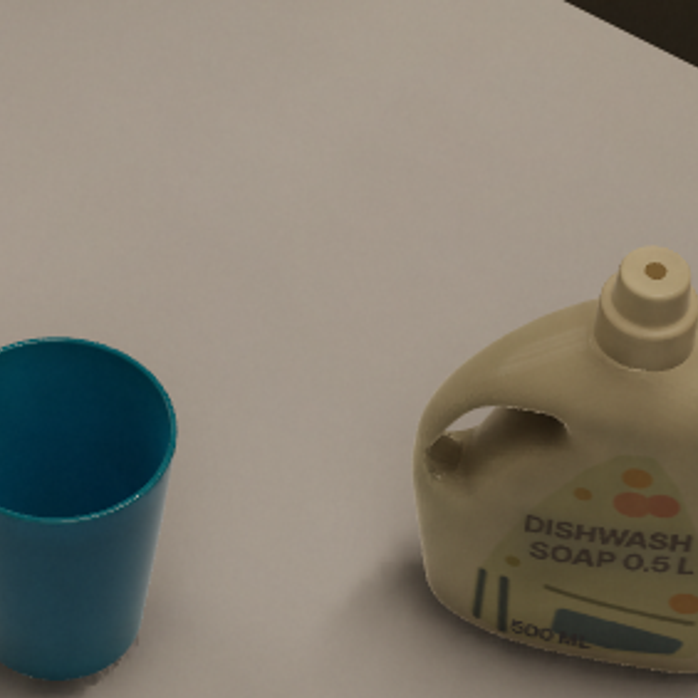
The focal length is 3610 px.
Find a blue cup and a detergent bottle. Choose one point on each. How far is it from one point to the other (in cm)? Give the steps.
Blue cup: at (40, 508), depth ≈ 65.6 cm
Detergent bottle: at (590, 473), depth ≈ 60.9 cm
Offset across the image ≈ 9.4 cm
Depth offset = 65.6 - 60.9 = 4.7 cm
Distance = √(offset across the image² + depth offset²) = √(9.4² + 4.7²) = 10.5 cm
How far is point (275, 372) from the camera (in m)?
0.69
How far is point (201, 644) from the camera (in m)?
0.65
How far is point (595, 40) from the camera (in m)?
0.75
